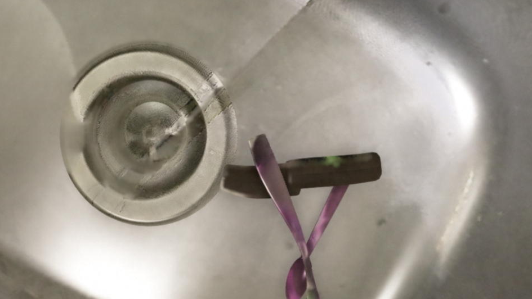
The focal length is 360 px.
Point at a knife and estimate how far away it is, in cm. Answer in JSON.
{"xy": [323, 172], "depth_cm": 24.6}
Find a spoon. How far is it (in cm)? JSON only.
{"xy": [332, 198], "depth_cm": 26.0}
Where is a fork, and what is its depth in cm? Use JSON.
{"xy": [268, 163], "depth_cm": 23.7}
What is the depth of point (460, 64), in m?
0.243
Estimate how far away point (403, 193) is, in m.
0.272
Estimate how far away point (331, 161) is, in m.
0.246
